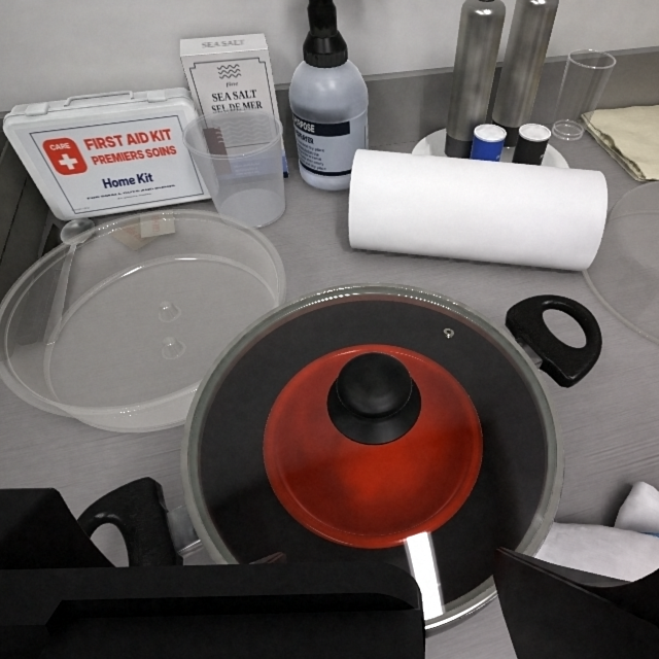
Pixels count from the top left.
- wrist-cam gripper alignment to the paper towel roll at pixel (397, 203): 1.8 centimeters right; 6.1 centimeters up
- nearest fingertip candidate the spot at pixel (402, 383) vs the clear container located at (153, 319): the spot at pixel (402, 383)
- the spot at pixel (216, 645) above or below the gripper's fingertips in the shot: below
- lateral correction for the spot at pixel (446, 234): 7.2 centimeters right
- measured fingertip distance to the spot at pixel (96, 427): 37.2 centimeters
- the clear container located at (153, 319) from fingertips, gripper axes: 24.4 centimeters left; 5.2 centimeters down; 34.9 centimeters forward
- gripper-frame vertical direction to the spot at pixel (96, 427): down
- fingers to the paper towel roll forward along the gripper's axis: 40.7 centimeters
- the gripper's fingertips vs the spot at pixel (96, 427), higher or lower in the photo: lower
